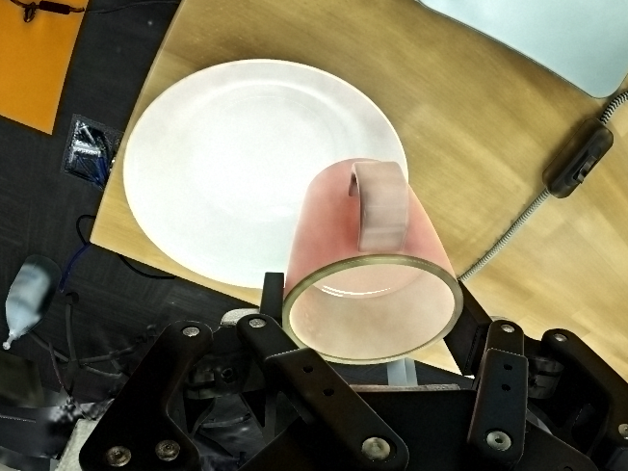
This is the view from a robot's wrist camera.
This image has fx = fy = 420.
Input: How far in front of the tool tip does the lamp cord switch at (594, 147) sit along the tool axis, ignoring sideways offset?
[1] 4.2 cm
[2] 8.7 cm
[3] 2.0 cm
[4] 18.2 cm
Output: 2
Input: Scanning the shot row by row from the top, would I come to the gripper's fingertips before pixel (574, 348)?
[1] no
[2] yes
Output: 2
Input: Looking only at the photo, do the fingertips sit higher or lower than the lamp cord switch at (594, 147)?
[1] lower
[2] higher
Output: 1
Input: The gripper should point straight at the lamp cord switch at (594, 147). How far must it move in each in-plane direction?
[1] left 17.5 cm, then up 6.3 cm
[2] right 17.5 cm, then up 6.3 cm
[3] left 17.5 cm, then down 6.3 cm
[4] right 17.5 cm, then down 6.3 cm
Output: 2
